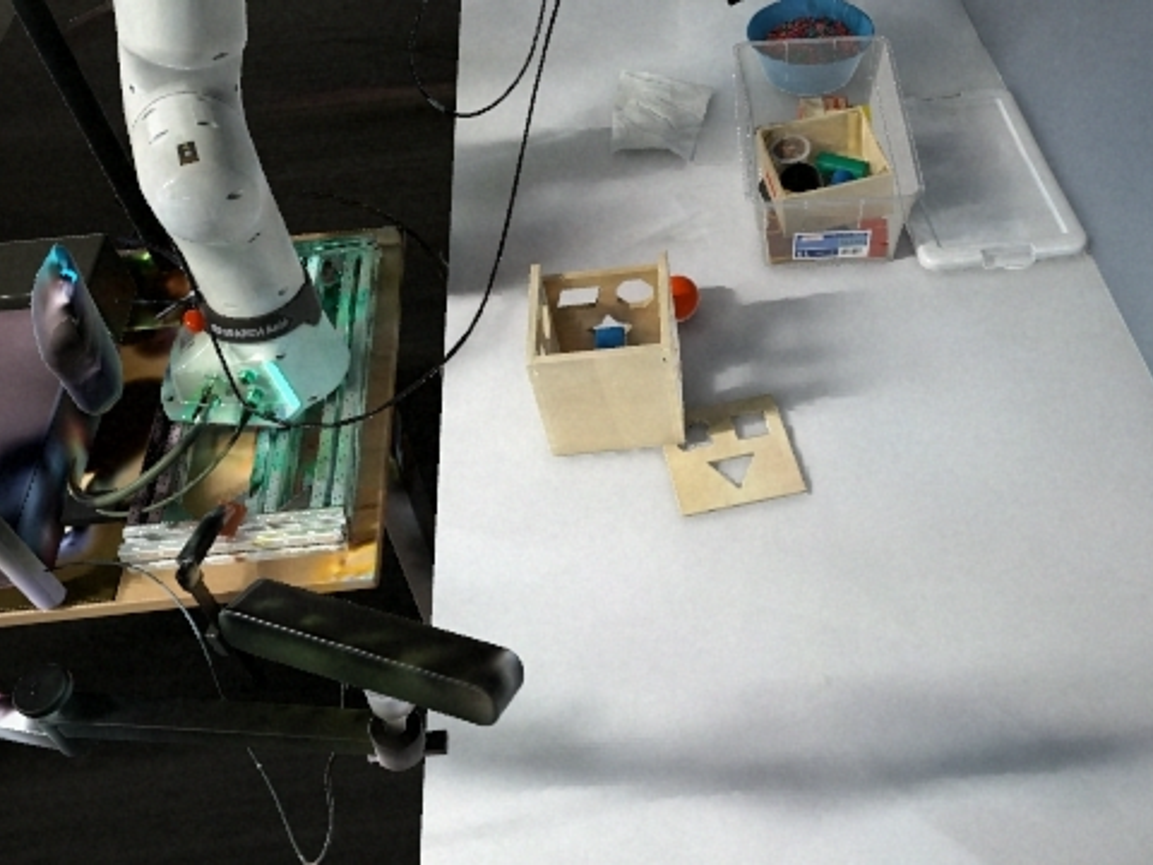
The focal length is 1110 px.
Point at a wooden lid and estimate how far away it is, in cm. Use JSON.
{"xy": [714, 491], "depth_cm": 111.2}
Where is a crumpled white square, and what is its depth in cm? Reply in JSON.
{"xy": [678, 109], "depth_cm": 153.1}
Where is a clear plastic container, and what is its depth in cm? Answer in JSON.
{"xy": [791, 224], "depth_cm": 125.8}
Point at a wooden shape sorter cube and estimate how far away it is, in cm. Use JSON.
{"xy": [630, 392], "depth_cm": 108.6}
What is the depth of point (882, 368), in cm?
121.4
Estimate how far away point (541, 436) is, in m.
1.176
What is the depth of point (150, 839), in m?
1.999
